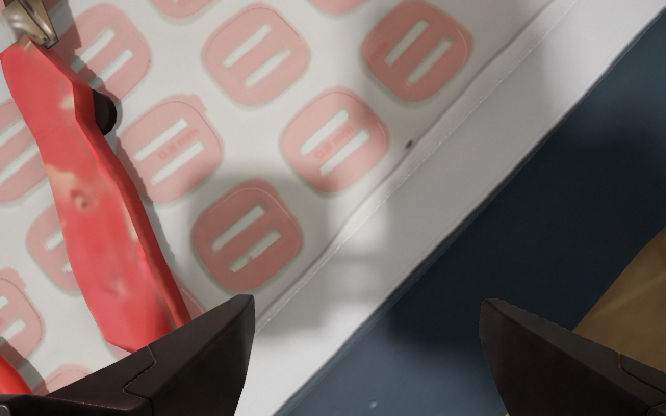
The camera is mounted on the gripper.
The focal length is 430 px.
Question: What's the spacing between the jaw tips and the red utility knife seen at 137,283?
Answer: 0.100 metres

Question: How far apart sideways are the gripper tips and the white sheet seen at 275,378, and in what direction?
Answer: left: 0.034 metres

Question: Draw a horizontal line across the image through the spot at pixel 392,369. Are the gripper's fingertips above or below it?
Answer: above

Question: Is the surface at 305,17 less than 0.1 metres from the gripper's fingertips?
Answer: no

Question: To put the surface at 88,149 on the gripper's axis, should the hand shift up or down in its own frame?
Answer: up

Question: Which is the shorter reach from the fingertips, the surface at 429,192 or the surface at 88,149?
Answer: the surface at 429,192

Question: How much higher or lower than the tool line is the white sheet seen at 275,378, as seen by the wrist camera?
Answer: down: 0.063 metres

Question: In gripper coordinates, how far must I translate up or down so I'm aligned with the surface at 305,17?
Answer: up: 0.087 metres

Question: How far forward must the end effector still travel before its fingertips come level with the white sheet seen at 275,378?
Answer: 0.059 metres

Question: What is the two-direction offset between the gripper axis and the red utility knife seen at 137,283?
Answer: left: 0.084 metres, then down: 0.016 metres

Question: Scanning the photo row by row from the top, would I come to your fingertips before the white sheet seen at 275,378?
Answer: yes

